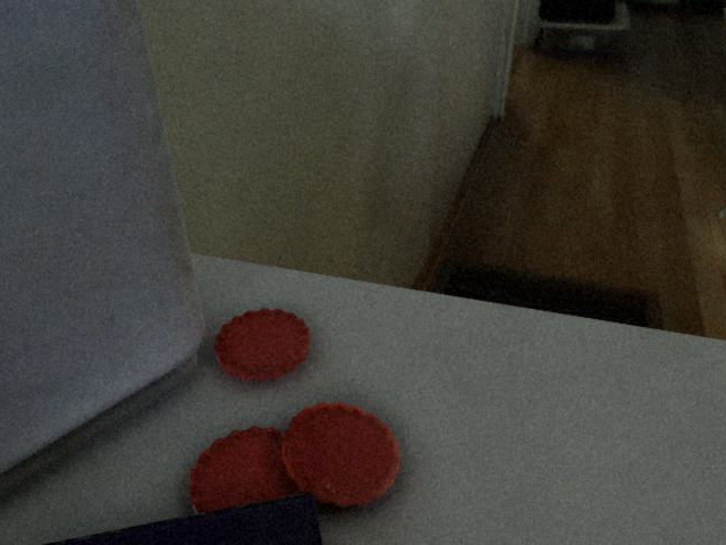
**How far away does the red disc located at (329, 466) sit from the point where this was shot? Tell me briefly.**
The depth is 0.159 metres.

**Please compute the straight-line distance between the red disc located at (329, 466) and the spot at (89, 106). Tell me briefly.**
They're about 0.106 metres apart.

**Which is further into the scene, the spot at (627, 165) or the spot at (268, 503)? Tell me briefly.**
The spot at (627, 165) is deeper.

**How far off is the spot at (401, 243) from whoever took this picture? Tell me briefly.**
I'd estimate 1.091 metres.

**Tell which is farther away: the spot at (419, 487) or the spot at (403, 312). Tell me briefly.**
The spot at (403, 312) is more distant.

